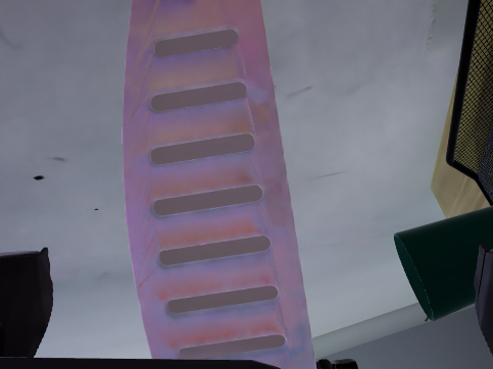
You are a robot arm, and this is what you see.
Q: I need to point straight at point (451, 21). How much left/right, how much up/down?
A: Right by 0.158 m / up by 0.068 m.
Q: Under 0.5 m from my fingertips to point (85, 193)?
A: Yes.
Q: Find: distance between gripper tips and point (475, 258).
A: 0.305 m.
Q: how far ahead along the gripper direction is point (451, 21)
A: 0.317 m.
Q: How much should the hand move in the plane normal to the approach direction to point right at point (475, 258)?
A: Right by 0.162 m / down by 0.102 m.
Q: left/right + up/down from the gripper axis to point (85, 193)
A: Left by 0.162 m / down by 0.086 m.
